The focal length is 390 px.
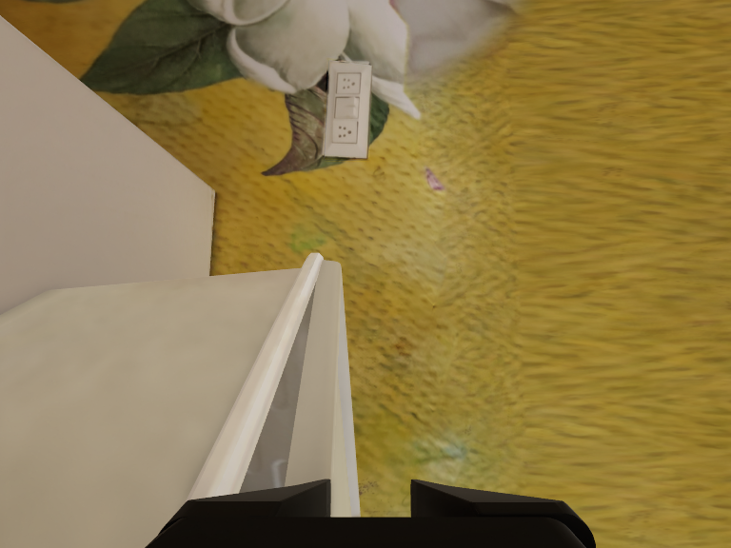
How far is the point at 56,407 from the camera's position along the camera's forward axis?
0.686 ft

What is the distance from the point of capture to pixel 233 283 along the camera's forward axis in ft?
1.170

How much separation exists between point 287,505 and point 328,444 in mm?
139

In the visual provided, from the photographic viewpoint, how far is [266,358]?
0.705 feet

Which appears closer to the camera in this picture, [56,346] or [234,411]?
[234,411]

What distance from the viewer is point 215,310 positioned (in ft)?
1.006

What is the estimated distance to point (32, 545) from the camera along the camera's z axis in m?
0.137

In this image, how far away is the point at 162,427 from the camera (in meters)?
0.188

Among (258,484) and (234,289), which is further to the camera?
(258,484)

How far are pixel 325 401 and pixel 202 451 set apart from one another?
77 mm

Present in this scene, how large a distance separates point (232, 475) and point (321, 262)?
25.0cm

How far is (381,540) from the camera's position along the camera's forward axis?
2.40 inches

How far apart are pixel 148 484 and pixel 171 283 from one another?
0.246 m

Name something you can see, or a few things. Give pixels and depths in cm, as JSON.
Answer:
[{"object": "lidded container", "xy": [320, 432], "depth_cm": 21.0}]

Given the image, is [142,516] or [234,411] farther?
[234,411]

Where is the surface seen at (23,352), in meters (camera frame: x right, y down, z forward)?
(-0.239, 0.055, 0.269)

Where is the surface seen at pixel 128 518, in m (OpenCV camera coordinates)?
(-0.088, 0.092, 0.144)

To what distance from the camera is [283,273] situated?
37.1 centimetres
